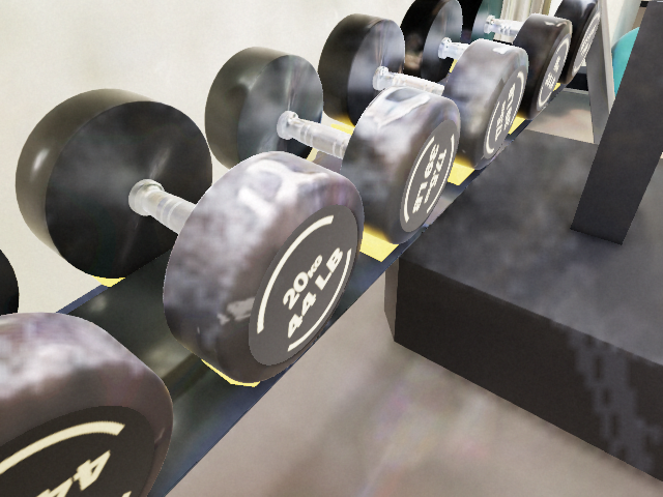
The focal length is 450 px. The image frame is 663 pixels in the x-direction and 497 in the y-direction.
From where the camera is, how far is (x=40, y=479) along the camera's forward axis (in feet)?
0.75

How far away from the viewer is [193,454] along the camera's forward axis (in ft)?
1.28

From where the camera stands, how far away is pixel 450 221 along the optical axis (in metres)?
0.81

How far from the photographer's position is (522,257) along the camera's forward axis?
0.73 m

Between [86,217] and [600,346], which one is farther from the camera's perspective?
[600,346]

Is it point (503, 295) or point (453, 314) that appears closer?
point (503, 295)

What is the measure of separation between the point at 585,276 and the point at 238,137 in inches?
21.46

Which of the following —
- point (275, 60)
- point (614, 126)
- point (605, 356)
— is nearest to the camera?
point (275, 60)

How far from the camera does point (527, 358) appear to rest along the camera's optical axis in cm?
68.3

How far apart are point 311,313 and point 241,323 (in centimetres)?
9.9

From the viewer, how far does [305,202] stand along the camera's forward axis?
1.066ft

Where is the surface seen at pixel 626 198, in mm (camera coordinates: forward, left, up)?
(700, -455, 78)

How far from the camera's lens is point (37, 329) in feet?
0.80

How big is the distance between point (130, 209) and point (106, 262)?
2.38 inches

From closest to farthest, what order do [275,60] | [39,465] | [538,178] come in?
1. [39,465]
2. [275,60]
3. [538,178]

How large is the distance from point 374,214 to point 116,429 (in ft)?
1.04

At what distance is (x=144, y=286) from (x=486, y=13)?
95.1 centimetres

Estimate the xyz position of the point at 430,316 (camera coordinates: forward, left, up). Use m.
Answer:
(0.768, -0.168, -0.115)

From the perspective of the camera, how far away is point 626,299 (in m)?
0.64

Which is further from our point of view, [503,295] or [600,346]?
[503,295]

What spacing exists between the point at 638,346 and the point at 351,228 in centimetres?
43.7

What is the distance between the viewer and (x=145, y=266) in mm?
507

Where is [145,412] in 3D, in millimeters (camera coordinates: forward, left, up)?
(276, 113, -100)
